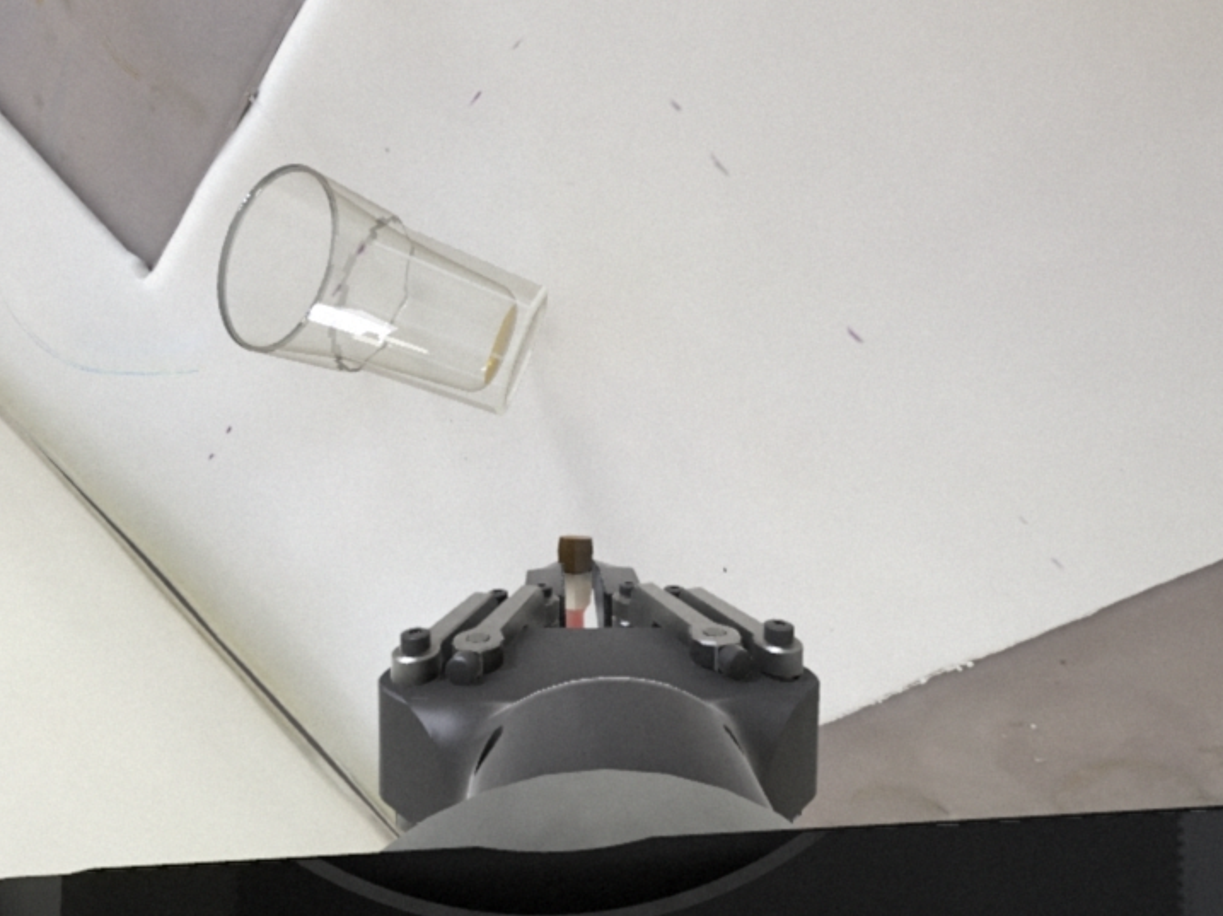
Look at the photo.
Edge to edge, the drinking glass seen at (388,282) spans 7 centimeters.
